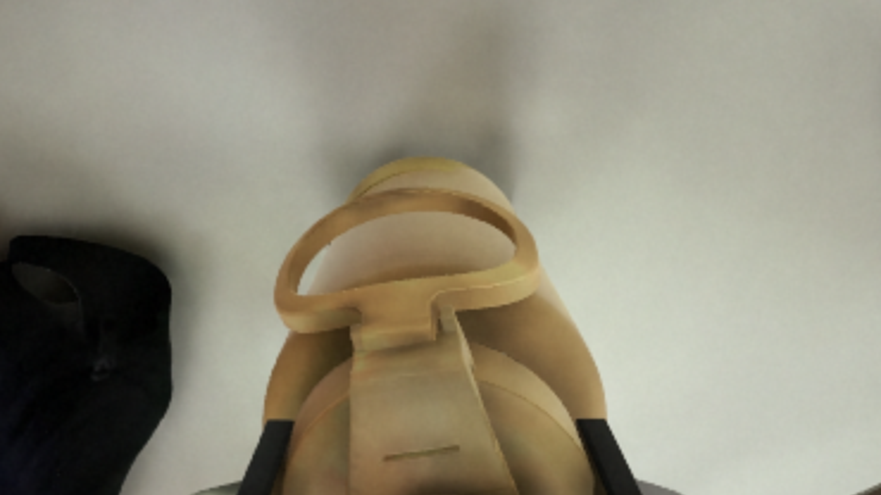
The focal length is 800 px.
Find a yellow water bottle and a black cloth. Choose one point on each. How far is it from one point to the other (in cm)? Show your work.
Yellow water bottle: at (486, 384), depth: about 16.2 cm
Black cloth: at (98, 343), depth: about 40.0 cm
Gap in the image plane: about 17.7 cm
Depth gap = 40.0 - 16.2 = 23.8 cm
Distance = sqrt(gap in the image plane^2 + depth gap^2) = sqrt(17.7^2 + 23.8^2) = 29.7 cm
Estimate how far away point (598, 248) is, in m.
0.425
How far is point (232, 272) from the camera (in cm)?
42.6
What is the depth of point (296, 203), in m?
0.415
